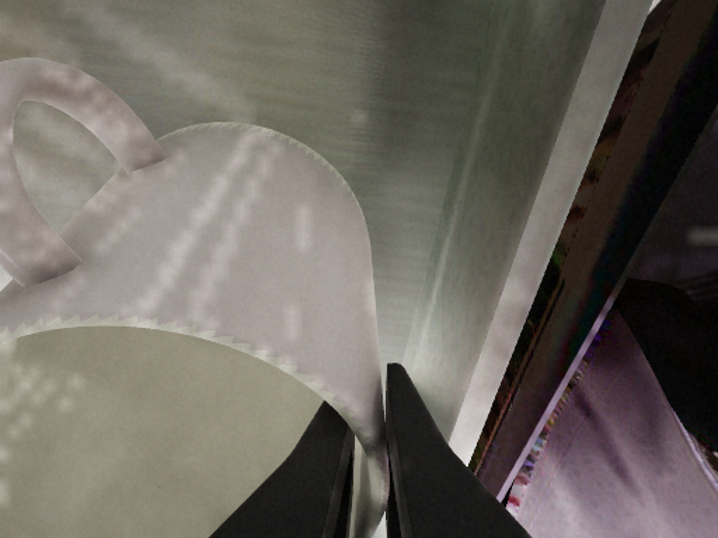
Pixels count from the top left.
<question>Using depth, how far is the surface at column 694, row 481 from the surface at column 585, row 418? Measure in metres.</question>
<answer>0.093 m</answer>
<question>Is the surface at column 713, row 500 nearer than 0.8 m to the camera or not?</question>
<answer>yes</answer>
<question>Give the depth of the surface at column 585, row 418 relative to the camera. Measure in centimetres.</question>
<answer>45.8 cm</answer>
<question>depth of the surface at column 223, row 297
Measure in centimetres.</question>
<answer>8.1 cm</answer>
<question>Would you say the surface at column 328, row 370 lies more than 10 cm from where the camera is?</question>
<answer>no</answer>
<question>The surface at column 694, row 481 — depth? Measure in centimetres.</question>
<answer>43.5 cm</answer>
